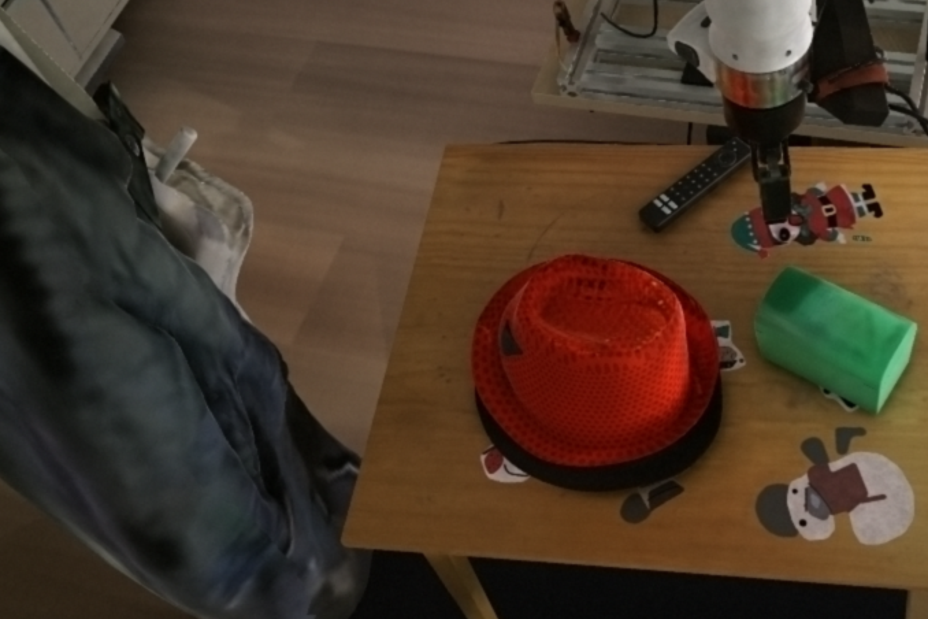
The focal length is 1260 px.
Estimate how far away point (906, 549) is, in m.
1.121
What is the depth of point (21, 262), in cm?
99.9
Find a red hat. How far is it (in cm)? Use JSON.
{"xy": [630, 385], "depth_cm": 112.8}
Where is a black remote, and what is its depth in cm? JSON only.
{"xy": [686, 185], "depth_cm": 138.9}
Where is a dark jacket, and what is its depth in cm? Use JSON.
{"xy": [41, 234], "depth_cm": 99.7}
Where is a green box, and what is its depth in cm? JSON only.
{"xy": [854, 358], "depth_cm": 115.7}
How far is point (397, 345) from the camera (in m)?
1.332
